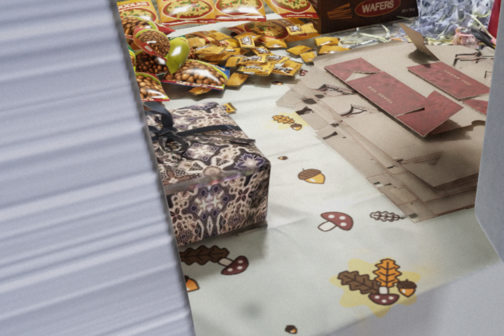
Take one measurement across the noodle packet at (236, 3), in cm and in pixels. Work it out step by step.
Actual size: about 8.5 cm
Edge pixels: (215, 3), (263, 4)
Size in pixels = sqrt((263 - 215)^2 + (4 - 3)^2) = 48 px
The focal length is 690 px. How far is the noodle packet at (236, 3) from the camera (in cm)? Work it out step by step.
Distance from the camera = focal length * actual size / size in pixels = 690 * 8.5 / 48 = 122.2 cm
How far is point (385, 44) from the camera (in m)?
1.199
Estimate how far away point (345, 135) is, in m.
0.931
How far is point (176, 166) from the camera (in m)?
0.709
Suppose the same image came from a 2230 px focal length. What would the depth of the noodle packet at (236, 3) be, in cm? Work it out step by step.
Distance from the camera = focal length * actual size / size in pixels = 2230 * 8.5 / 48 = 394.9 cm
